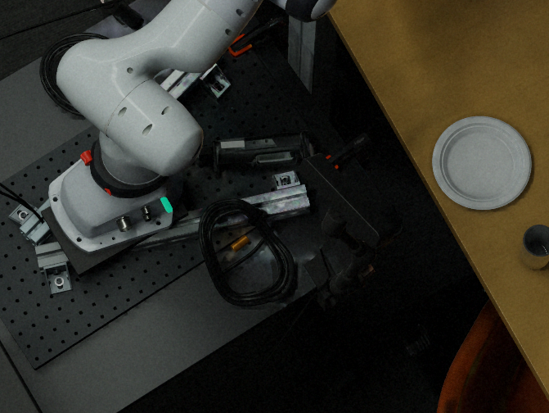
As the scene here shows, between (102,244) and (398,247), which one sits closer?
(102,244)

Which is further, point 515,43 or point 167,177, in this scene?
point 515,43

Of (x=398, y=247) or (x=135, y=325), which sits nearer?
(x=135, y=325)

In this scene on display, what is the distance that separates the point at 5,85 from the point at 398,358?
118.2 centimetres

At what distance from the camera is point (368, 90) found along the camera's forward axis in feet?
15.809

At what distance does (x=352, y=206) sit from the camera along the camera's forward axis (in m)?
3.265

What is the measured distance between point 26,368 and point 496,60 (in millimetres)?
1023

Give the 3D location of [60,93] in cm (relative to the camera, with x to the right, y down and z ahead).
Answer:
(-36.3, -19.1, 381.4)

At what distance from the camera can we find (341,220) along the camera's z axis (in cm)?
330.5

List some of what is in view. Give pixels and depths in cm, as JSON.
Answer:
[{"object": "metal cup", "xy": [535, 256], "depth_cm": 384.1}, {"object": "white plate", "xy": [501, 159], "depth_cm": 397.4}]

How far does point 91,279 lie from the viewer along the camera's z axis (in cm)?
372.1

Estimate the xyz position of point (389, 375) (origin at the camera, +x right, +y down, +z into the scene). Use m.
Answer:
(0.237, 0.347, 4.618)

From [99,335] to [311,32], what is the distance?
0.886 metres

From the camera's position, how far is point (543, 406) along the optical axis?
13.587ft

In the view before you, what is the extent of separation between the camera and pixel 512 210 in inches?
155.36

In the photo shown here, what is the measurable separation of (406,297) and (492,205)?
2.531 ft

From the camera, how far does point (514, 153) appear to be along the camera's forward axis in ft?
13.036

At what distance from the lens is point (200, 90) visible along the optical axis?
3.827 metres
